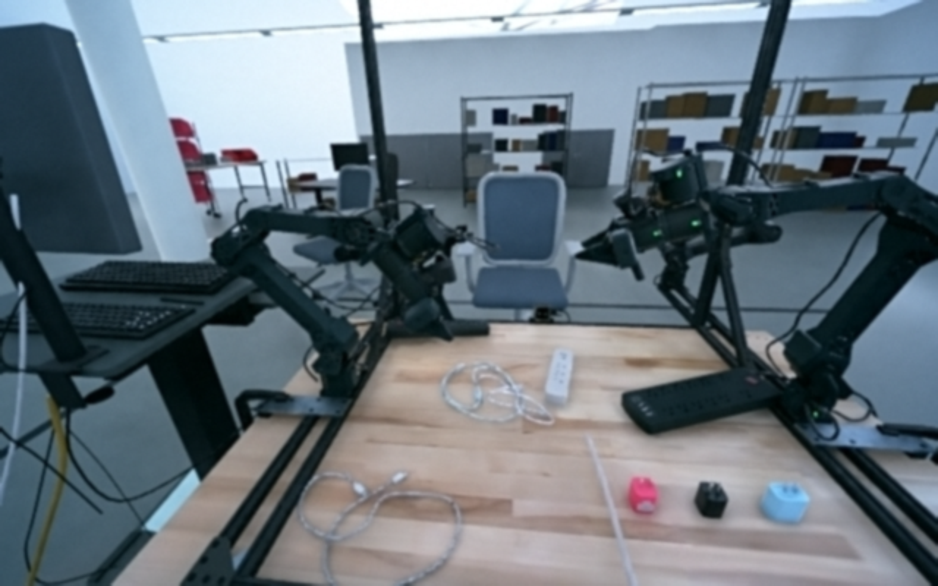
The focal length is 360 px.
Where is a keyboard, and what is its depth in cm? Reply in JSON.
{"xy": [154, 321], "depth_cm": 69.2}
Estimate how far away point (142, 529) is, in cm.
120.6
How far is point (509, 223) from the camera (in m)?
2.198
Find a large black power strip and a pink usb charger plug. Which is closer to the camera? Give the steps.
Large black power strip: at (732, 391), depth ≈ 71.7 cm
Pink usb charger plug: at (638, 494), depth ≈ 52.7 cm
Comparison: 52.7 < 71.7
Answer: pink usb charger plug
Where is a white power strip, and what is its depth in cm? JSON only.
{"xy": [562, 358], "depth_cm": 86.0}
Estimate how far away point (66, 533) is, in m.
1.306
